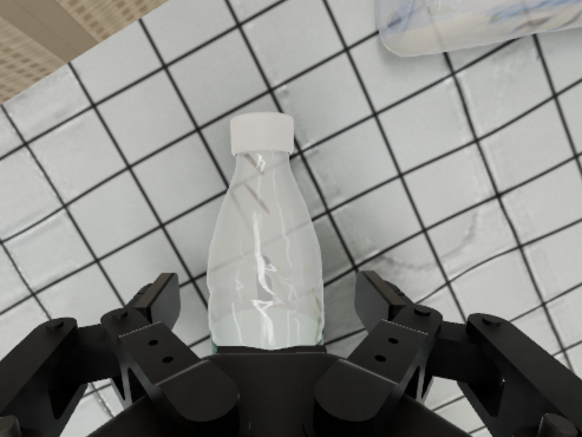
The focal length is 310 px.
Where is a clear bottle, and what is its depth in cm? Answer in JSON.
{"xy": [256, 282], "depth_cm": 13.3}
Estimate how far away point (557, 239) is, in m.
0.189
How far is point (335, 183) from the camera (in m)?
0.186
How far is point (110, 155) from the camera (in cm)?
18.5
